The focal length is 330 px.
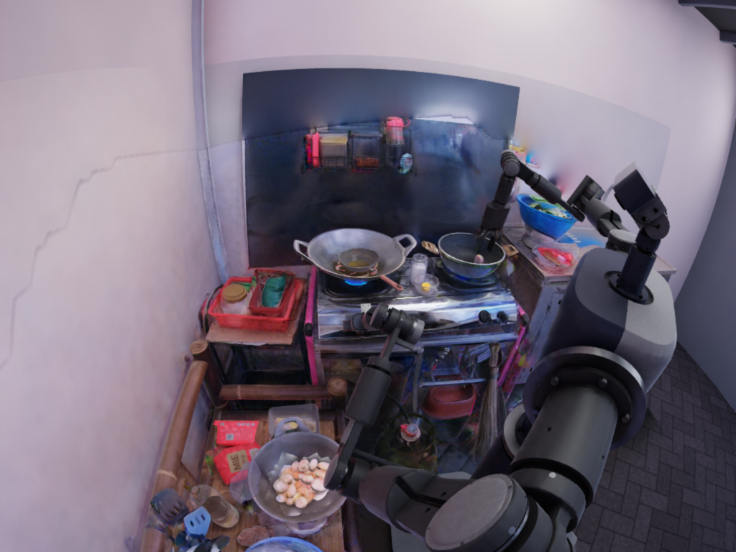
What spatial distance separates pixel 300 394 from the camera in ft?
3.586

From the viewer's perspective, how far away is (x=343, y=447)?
0.531 meters

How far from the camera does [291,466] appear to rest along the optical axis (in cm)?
89.8

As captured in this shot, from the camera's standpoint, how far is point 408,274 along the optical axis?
47.52 inches

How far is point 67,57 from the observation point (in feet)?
1.193

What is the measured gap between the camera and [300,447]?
37.36 inches

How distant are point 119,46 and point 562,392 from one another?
1.112 metres

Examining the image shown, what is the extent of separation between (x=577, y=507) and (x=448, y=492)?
0.129 meters

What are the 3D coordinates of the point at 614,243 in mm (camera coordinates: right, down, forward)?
(607, -80, 658)

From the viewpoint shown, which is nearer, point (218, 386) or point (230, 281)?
point (218, 386)

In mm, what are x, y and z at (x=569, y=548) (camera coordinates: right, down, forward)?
(179, 242, 184)

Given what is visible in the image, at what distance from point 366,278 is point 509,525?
844 millimetres

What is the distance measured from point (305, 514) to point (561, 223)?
50.51 inches

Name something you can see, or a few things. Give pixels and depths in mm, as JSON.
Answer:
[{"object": "cardboard sheet", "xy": [222, 333], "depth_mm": 1065}, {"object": "red basket", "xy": [279, 328], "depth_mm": 1070}, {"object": "silver wok", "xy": [392, 251], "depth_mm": 1201}, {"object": "slotted turner", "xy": [169, 494], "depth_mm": 562}]

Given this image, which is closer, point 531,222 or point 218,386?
point 218,386

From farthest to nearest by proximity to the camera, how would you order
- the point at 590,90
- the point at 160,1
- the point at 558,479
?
the point at 590,90, the point at 160,1, the point at 558,479

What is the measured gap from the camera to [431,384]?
1242 mm

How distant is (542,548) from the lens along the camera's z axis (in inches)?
6.75
